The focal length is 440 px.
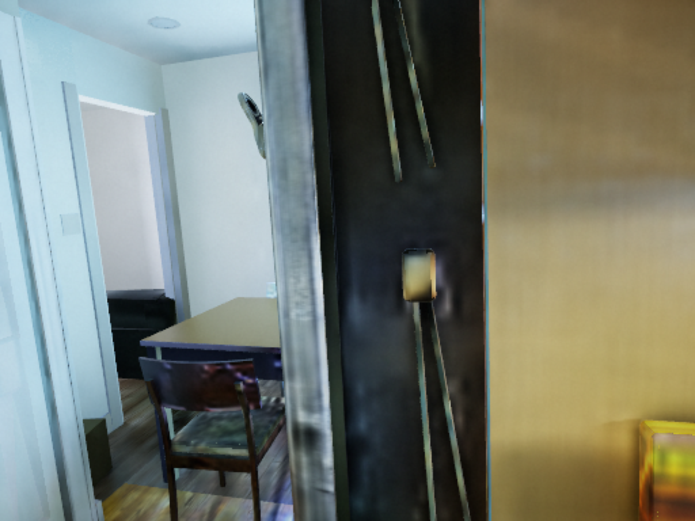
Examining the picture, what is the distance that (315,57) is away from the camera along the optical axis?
337 mm

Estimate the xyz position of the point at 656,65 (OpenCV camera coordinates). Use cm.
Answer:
(18.3, -11.5, 26.3)

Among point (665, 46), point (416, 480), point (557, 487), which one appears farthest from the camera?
point (416, 480)

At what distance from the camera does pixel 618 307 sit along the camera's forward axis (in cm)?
28.8

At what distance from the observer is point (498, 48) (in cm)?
28.2

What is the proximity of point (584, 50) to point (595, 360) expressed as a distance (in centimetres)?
19.7

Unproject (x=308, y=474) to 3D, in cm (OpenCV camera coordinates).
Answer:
(-3.4, 18.8, 39.1)

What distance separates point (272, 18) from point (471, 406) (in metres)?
0.33

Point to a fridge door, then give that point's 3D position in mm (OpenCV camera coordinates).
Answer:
(299, 310), at (-40, 41, 369)

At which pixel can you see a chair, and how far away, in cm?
[234,403], 161.1 cm

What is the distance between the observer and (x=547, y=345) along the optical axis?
0.30 meters

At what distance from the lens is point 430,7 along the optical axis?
30.7 centimetres

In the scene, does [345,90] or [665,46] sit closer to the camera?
[665,46]

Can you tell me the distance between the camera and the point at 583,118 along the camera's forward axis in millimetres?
276

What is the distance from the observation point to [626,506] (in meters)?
0.31

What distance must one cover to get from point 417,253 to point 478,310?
6.4 centimetres

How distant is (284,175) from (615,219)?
236 mm

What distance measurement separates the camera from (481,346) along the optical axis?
1.096ft

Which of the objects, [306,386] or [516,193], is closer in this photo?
[516,193]
